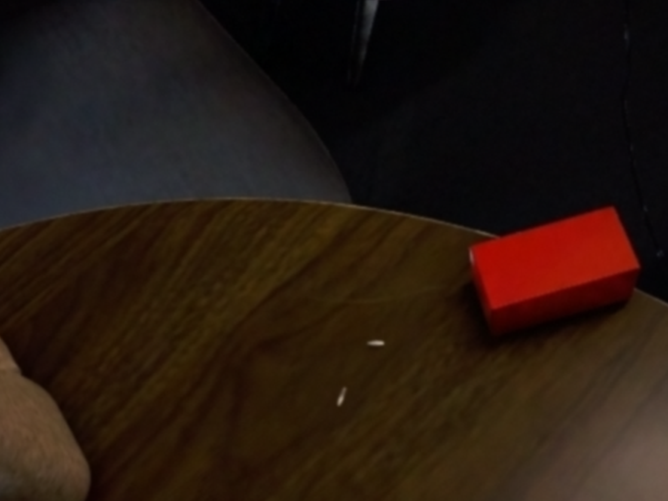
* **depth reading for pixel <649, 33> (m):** 1.673
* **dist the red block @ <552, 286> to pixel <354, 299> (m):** 0.087
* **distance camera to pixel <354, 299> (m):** 0.371
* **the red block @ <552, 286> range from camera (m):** 0.326
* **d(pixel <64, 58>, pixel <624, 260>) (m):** 1.201
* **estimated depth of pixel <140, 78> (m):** 1.320
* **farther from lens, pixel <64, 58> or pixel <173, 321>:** pixel <64, 58>
